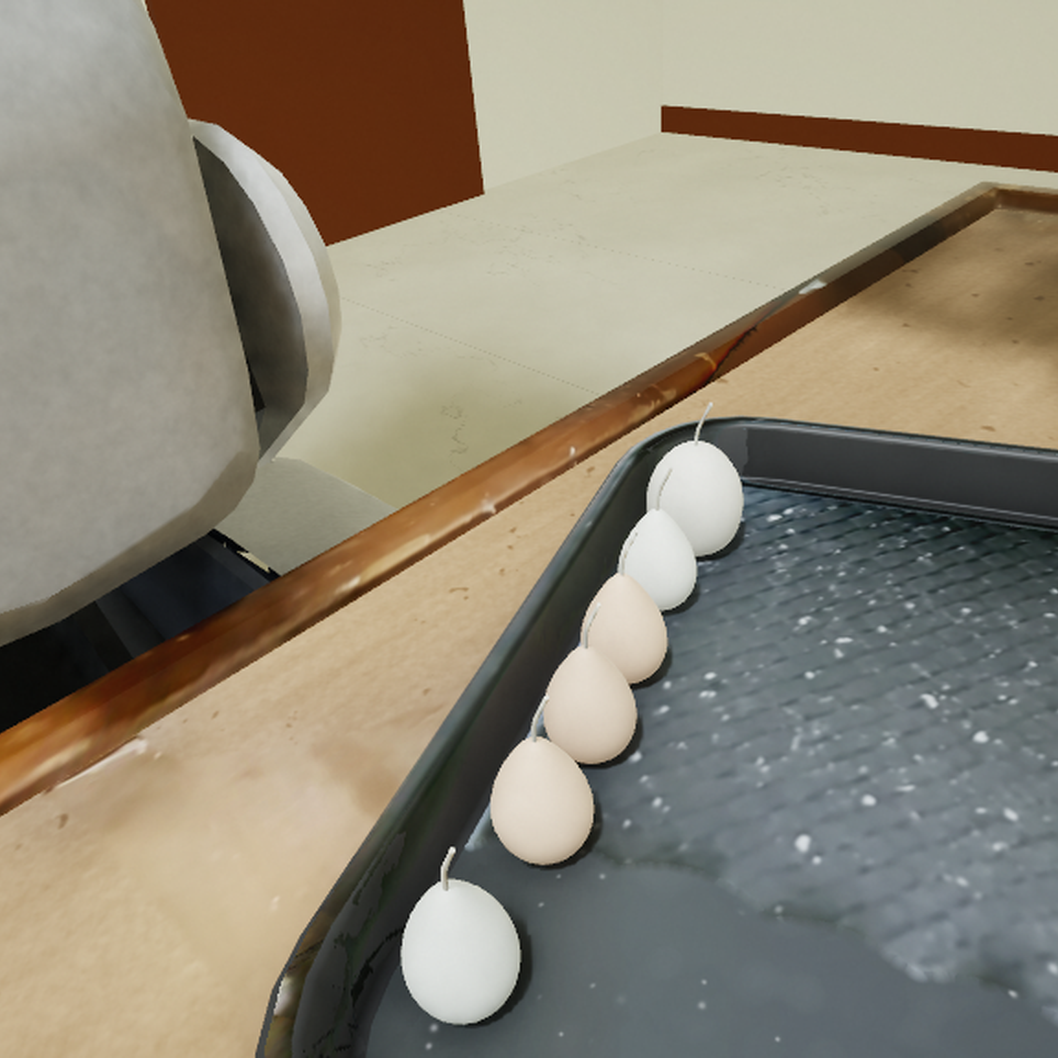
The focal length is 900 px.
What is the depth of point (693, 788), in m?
0.23
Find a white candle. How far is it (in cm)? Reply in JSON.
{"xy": [454, 974], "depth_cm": 17.3}
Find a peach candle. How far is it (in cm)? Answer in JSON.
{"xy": [603, 700], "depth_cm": 22.4}
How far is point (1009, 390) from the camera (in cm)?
38.8
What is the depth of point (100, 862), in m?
0.23
